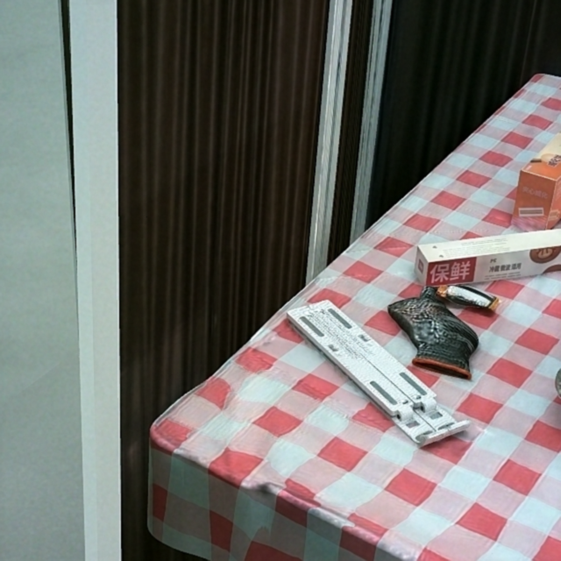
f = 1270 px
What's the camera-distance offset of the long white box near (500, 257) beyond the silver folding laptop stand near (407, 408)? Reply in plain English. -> 0.8 feet farther.
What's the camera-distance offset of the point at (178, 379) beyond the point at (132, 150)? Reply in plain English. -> 0.8 feet farther.
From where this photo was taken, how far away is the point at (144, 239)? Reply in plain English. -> I'd estimate 4.8 feet.
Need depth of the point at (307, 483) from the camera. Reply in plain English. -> About 4.1 feet from the camera.
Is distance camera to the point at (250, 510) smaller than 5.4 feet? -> Yes.
